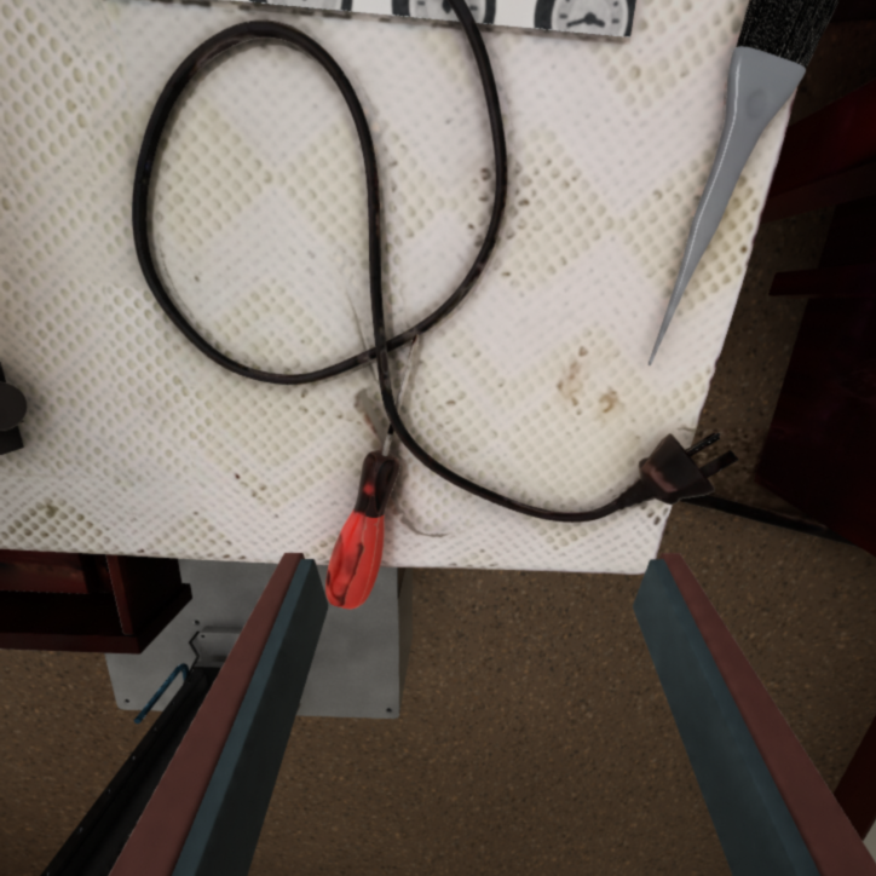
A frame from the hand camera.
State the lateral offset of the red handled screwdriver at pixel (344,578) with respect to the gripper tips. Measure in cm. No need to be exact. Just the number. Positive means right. -7
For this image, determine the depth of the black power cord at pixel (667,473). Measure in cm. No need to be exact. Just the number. 21
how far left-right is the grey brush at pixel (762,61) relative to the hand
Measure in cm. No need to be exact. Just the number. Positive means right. 12
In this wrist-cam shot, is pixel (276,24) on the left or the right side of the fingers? left
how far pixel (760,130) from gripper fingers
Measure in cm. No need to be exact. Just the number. 21
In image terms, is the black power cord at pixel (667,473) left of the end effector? Nope.
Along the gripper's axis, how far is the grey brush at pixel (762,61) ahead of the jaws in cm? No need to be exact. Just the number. 15
